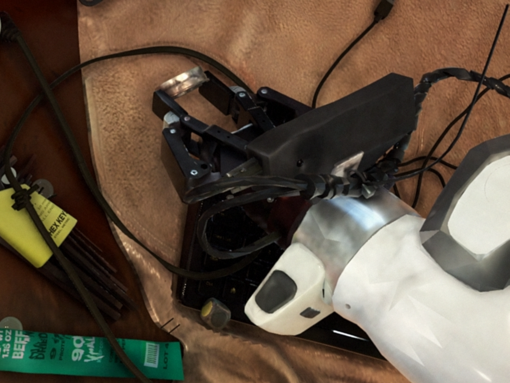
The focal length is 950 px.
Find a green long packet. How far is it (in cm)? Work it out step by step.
Pixel: (71, 351)
Edge pixels: (1, 370), (5, 328)
Size in pixels = sqrt((5 - 1)^2 + (370 - 328)^2) = 42 px
Actual size: about 3.2 cm
Depth = focal length * actual size / size in pixels = 950 * 3.2 / 42 = 72.4 cm
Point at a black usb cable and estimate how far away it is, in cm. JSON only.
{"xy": [379, 12], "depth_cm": 93.7}
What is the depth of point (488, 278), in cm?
57.4
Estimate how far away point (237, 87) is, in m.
0.773
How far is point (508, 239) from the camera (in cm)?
56.9
